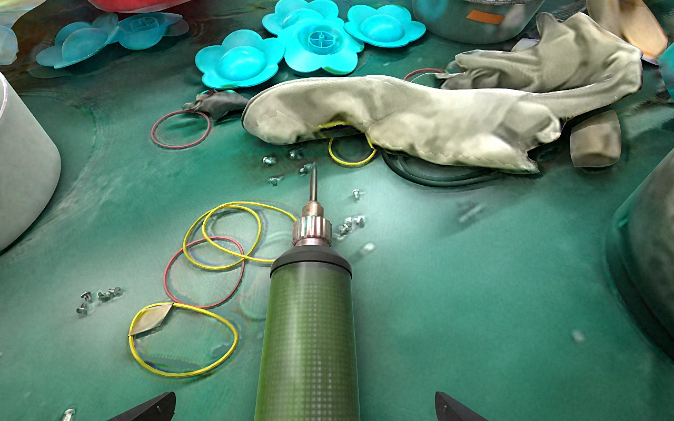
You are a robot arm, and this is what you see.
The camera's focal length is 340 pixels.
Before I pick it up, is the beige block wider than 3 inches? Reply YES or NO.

NO.

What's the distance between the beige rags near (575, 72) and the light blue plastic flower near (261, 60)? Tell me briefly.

Straight line: 9.4 inches.

